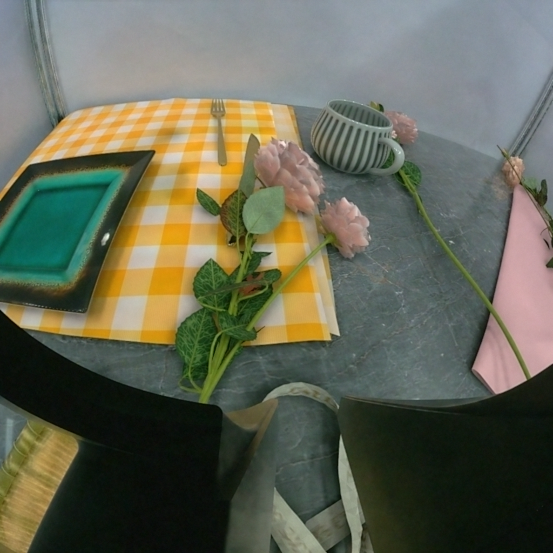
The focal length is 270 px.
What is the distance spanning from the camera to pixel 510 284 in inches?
9.87

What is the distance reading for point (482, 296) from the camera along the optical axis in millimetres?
209

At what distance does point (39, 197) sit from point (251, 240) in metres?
0.278

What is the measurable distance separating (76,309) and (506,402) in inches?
8.44

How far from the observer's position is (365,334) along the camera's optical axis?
0.206 metres

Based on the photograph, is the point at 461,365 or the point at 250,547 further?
the point at 461,365

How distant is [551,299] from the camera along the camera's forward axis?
25.6 centimetres

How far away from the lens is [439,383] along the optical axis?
0.611 feet

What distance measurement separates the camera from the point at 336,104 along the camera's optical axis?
1.030 ft

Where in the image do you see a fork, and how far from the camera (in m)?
(221, 156), 0.305 m

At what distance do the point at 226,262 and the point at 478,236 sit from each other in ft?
1.103

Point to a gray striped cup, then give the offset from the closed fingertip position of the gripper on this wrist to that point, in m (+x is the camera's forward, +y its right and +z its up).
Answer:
(339, 140), offset (0.191, 0.062, 0.208)

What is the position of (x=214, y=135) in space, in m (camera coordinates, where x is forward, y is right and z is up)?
(0.342, -0.087, 0.197)

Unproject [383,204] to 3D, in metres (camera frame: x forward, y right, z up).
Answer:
(0.305, 0.129, 0.087)

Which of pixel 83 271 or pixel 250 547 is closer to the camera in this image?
pixel 250 547

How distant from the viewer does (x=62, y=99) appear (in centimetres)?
35.2

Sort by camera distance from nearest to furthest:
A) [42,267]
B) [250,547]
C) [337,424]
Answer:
1. [250,547]
2. [337,424]
3. [42,267]

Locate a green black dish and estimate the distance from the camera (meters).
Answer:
(36, 248), 0.197 meters

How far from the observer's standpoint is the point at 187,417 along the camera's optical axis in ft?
0.066

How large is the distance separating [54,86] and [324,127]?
53.4 centimetres
